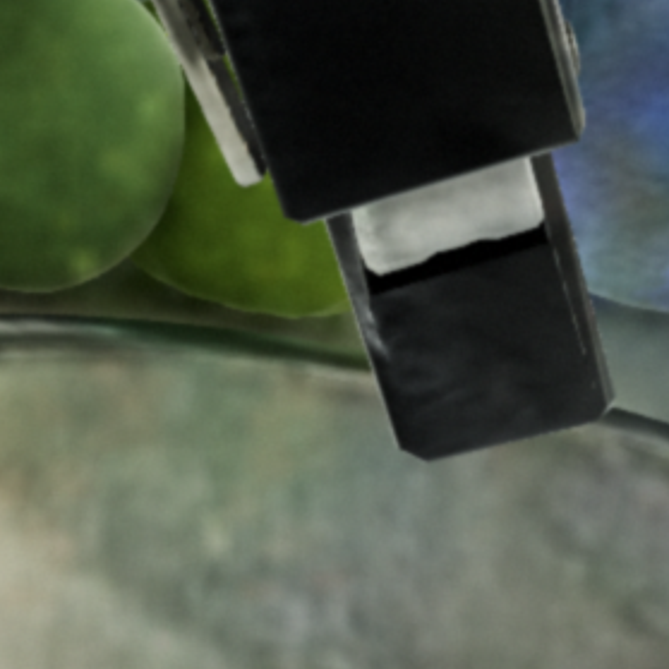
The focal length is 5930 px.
camera to pixel 404,171 distance pls
a) 50 cm
b) 24 cm
c) 102 cm
a

Does pixel 104,526 lie farther from the camera than pixel 507,46?
a) No
b) Yes
b

Which one is less deep in the scene, pixel 147,77 or pixel 348,87?
a) pixel 147,77
b) pixel 348,87
b

